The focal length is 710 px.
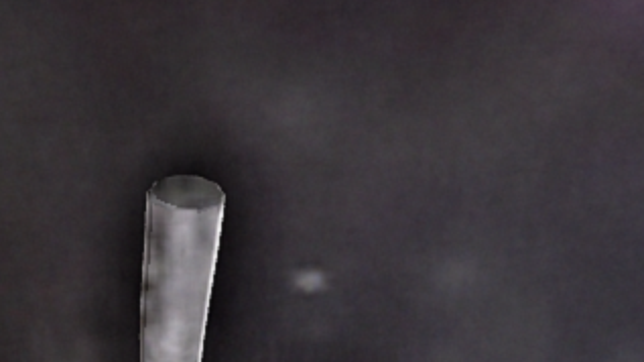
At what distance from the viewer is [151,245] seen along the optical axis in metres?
0.104

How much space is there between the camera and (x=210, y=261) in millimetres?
107

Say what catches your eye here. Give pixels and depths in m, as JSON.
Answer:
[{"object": "grey tapered rod", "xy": [171, 210], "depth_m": 0.100}]

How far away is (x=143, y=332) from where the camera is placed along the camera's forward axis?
0.371 ft

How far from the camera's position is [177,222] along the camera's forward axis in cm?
10.1

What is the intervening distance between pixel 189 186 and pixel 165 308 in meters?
0.020

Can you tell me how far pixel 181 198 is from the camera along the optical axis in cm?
10.2

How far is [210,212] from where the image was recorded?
0.335 ft

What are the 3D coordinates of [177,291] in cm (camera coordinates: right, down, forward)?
(-2.2, 1.7, 10.7)

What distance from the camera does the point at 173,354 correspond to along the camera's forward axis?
4.44 inches

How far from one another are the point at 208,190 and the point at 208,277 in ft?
0.046

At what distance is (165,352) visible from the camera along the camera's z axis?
112 mm

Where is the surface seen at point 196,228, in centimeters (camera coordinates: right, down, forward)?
(-1.8, 0.7, 10.2)
